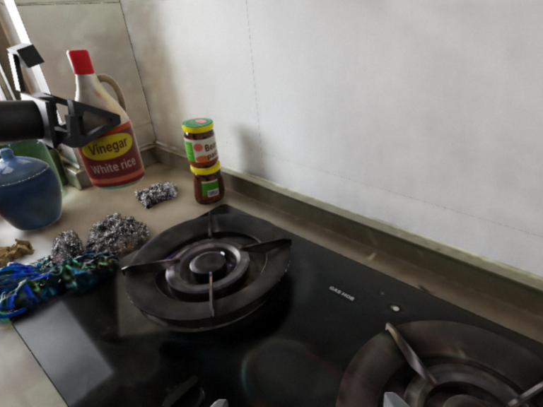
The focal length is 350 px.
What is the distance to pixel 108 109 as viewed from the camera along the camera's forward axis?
0.588 m

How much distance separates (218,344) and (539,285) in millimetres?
445

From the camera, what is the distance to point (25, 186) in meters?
0.713

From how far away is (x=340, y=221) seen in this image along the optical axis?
0.652 m

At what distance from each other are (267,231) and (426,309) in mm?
284

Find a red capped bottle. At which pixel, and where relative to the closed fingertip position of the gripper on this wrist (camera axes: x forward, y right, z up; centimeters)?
[125, 165], offset (52.4, -25.8, 12.7)

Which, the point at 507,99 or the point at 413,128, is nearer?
the point at 507,99

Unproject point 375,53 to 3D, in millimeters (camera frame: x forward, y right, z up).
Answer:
(486, 150, 216)

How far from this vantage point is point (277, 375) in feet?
1.371

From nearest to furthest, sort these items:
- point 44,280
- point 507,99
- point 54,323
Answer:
1. point 507,99
2. point 54,323
3. point 44,280

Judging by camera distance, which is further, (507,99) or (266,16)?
(266,16)

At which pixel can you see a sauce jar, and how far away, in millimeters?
(194, 140), 732 millimeters

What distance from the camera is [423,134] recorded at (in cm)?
48.4

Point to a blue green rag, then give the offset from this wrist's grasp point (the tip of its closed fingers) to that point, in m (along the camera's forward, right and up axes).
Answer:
[39, 282], offset (0.470, -0.363, -0.059)

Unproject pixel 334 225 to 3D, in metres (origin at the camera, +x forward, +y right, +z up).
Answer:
(0.667, 0.125, -0.043)

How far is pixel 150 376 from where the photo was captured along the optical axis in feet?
1.433

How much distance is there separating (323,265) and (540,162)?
0.341 metres

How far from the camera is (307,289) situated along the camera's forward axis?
0.535 meters

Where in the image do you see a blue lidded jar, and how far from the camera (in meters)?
[23,214], 0.732 meters

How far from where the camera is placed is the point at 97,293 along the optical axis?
57.5 cm

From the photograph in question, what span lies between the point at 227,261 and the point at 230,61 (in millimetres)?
393
